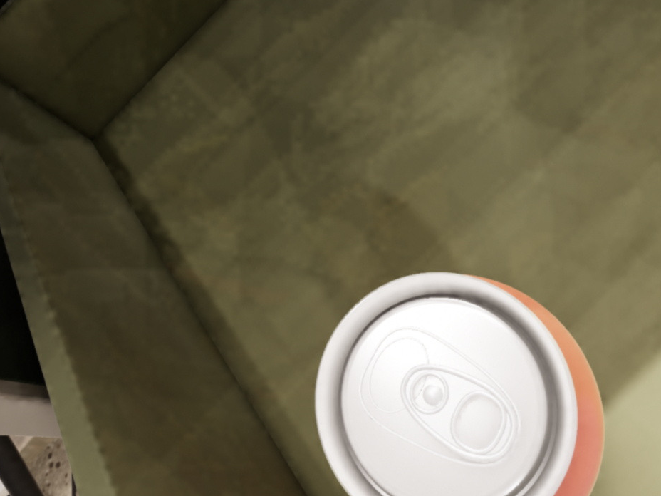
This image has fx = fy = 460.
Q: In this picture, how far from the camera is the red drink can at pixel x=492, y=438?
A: 0.094 m
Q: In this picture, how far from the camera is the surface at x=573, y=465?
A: 0.091 m
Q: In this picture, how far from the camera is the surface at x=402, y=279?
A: 0.110 m
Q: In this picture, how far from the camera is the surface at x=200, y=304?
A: 0.288 m
